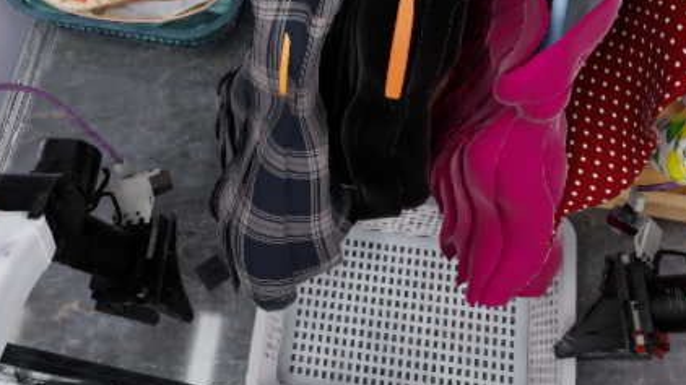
The estimated distance from the surface at x=651, y=268 to the surface at x=560, y=332 is 11.6 cm.
From the camera's viewpoint, the closer of the surface at x=311, y=177 and the surface at x=204, y=60 is the surface at x=311, y=177.
The z-distance from the camera to the surface at x=236, y=226 is 68.6 cm.
The distance separating the surface at x=311, y=177 and the surface at x=236, y=226 is roughly 9.9 cm.
The surface at x=534, y=267 is at a depth of 69.7 cm.
The 3D distance between the surface at x=534, y=267 and the surface at x=204, y=60 comes to 55.3 cm.
The surface at x=560, y=332 lies at roughly 79.3 cm from the camera.
